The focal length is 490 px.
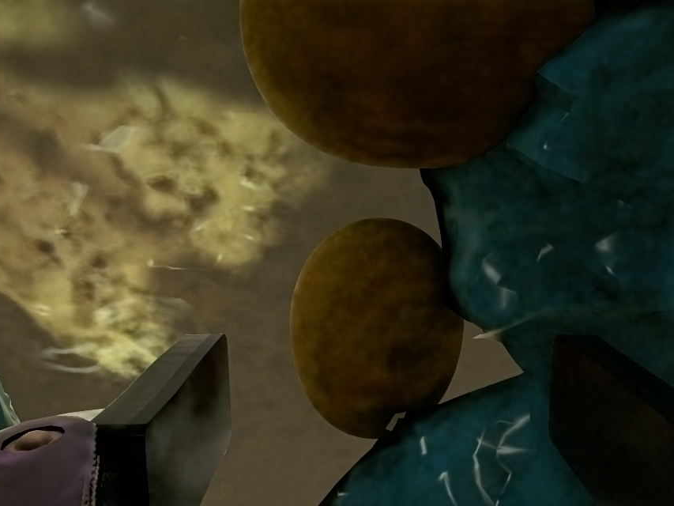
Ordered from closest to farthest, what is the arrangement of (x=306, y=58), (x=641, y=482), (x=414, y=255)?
1. (x=641, y=482)
2. (x=306, y=58)
3. (x=414, y=255)

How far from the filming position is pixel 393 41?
79 millimetres

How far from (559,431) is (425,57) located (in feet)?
0.23

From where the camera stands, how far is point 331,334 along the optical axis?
11.3 cm

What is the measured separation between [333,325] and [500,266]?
1.55 inches

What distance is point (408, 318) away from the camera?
0.361 feet

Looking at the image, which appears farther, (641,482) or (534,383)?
(534,383)

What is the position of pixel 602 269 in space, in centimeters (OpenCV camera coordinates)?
(5.2, 0.3, 9.3)

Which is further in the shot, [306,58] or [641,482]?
[306,58]

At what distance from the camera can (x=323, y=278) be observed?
0.372ft

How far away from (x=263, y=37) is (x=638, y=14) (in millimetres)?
65

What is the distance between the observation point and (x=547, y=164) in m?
0.09

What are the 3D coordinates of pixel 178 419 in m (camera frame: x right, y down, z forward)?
(-0.021, 0.023, 0.067)

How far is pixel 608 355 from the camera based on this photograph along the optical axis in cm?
7.7

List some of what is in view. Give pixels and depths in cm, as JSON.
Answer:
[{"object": "brown potato", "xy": [365, 339], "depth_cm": 11.1}]

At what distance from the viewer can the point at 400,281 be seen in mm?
109

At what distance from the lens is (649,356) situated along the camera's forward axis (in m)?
0.10

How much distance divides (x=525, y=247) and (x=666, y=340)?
0.03 meters
